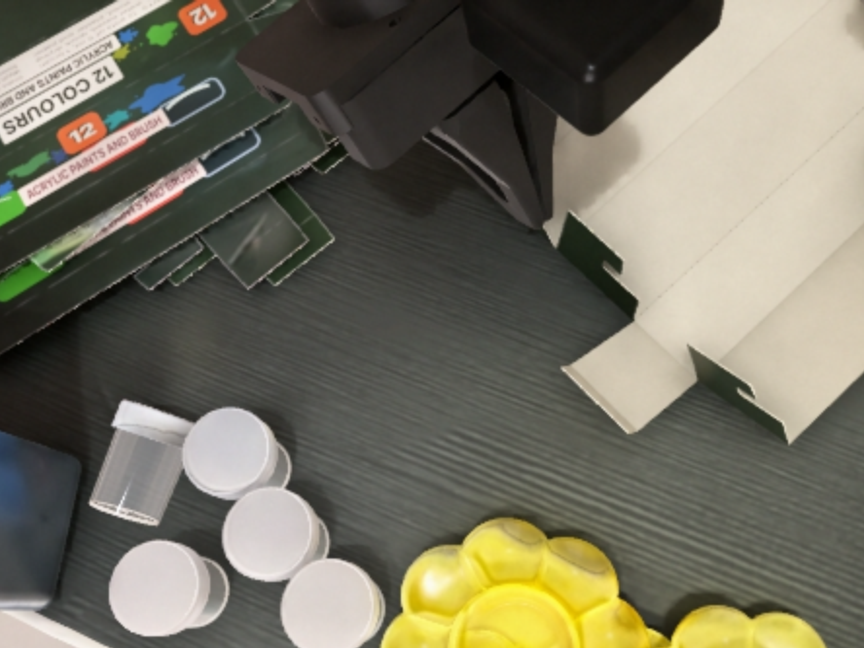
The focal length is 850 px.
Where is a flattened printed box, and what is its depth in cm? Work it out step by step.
Pixel: (244, 242)
Opposite edges: (222, 261), (285, 210)
Span in pixels = √((285 - 222)² + (261 - 210)²) = 81 px
Physical span ≈ 3.2 cm
Distance from the camera = focal length × physical span / span in pixels = 850 × 3.2 / 81 = 33.6 cm
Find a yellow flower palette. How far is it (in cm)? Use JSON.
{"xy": [504, 631], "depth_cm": 28.2}
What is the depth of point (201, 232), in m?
0.334
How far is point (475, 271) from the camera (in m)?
0.328
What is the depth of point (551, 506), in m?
0.302
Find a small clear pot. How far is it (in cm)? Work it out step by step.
Pixel: (139, 491)
Opposite edges: (124, 519), (151, 439)
Span in pixels = √((151 - 124)² + (519 - 439)²) = 84 px
Physical span ≈ 2.8 cm
Distance from the camera = focal length × physical span / span in pixels = 850 × 2.8 / 84 = 28.3 cm
